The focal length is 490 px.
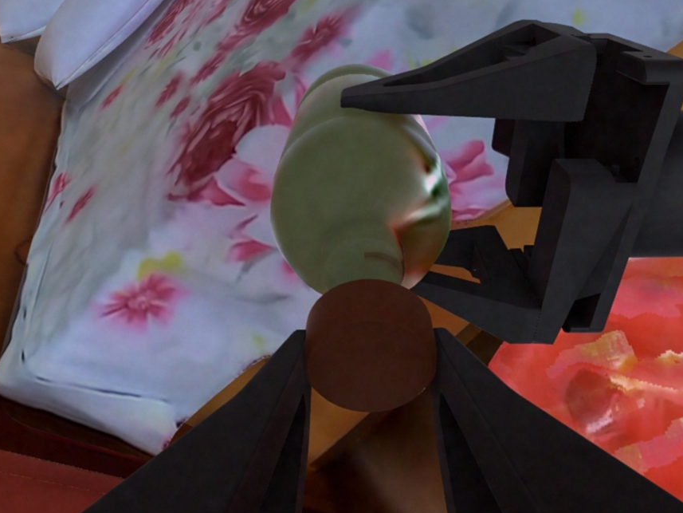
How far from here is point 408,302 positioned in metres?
0.10

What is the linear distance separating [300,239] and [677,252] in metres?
0.14

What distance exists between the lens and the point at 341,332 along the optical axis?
0.10 m

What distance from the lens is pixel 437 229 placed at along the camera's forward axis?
15.2cm

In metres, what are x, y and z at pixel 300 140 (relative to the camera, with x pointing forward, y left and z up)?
(0.163, 0.013, 0.038)

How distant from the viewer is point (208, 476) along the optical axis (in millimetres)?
58

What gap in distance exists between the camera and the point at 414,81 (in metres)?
0.18

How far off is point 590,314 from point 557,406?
0.623 ft

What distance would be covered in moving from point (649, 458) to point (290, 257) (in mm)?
318

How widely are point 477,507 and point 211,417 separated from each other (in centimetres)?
5.4

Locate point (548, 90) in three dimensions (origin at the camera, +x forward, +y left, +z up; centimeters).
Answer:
(14.3, -6.1, 4.8)

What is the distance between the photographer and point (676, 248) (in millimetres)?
176

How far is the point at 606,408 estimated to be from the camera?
0.34m

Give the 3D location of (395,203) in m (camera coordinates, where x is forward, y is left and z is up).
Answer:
(0.143, -0.016, 0.015)

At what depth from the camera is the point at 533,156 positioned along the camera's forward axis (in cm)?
20.0

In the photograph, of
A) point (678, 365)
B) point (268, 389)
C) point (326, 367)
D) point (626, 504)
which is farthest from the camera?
point (678, 365)

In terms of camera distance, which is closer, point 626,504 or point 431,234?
point 626,504

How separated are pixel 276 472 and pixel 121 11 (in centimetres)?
95.6

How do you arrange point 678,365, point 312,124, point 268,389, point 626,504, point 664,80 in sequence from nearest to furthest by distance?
point 626,504 < point 268,389 < point 664,80 < point 312,124 < point 678,365

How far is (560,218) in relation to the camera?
6.44 inches

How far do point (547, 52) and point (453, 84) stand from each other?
0.093ft

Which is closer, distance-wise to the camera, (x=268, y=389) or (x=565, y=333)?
(x=268, y=389)

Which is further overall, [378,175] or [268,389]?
[378,175]
